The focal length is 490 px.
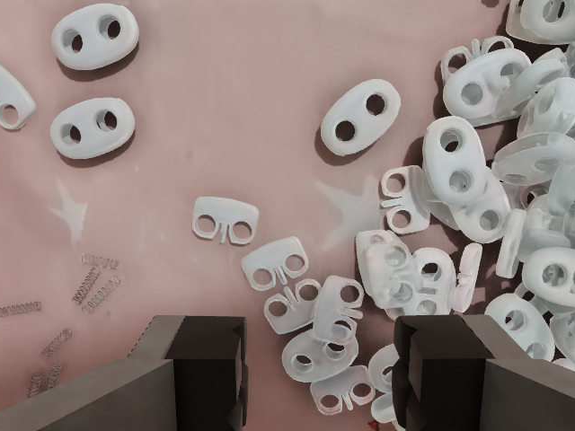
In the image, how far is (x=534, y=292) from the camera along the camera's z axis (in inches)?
4.86

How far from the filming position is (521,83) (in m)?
0.11

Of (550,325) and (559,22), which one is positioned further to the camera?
(550,325)

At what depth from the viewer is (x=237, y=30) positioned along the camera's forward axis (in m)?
0.13

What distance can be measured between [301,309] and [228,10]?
0.268 ft

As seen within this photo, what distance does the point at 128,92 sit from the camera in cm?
13.2

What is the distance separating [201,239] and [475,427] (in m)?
0.09

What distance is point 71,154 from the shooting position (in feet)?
0.42

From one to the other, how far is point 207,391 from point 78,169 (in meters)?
0.09

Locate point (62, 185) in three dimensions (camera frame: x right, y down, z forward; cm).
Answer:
(-6.2, -0.8, 13.7)

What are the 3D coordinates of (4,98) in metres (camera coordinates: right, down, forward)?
(-0.075, -0.031, 0.130)

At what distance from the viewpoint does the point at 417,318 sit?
0.08m

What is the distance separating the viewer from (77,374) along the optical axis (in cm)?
14.8

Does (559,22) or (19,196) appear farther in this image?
(19,196)

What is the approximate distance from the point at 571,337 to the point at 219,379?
4.11 inches

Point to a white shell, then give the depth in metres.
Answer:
[78,113], 0.125 metres

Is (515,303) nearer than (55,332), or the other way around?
(515,303)

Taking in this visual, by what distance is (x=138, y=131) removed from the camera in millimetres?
134
